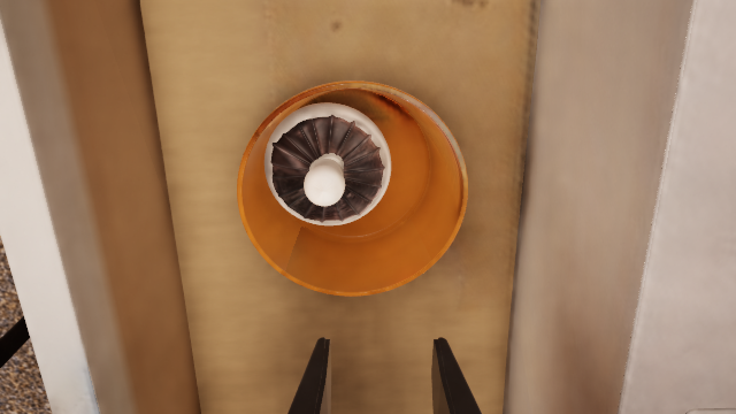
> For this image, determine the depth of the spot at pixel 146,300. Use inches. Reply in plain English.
It's roughly 7.6 inches from the lens.
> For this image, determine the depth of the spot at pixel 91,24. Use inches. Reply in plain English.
It's roughly 6.2 inches from the lens.
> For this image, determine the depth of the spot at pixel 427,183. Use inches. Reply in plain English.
It's roughly 8.5 inches from the lens.
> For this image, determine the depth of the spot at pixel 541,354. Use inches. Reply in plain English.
It's roughly 8.1 inches from the lens.
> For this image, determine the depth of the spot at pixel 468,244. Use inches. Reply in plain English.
It's roughly 9.0 inches from the lens.
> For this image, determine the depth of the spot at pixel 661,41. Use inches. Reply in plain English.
It's roughly 4.6 inches from the lens.
